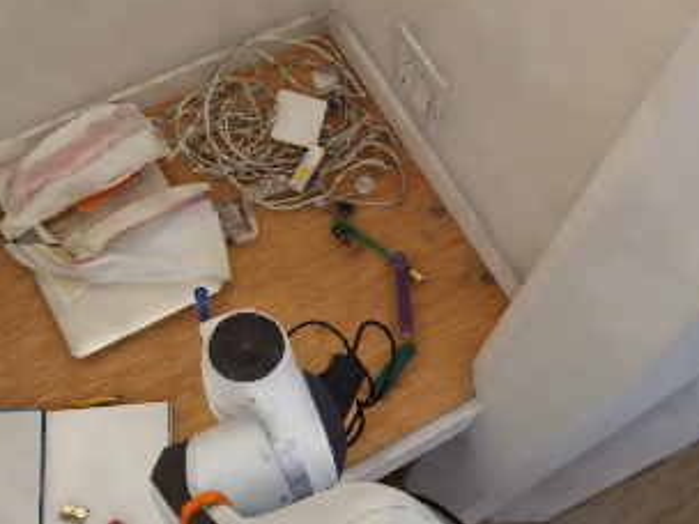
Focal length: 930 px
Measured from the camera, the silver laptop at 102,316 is 1.24 m away.
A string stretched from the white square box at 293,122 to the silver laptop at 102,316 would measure 0.38 m.
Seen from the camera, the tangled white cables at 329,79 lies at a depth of 1.39 m.
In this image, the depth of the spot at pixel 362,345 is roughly 1.27 m.
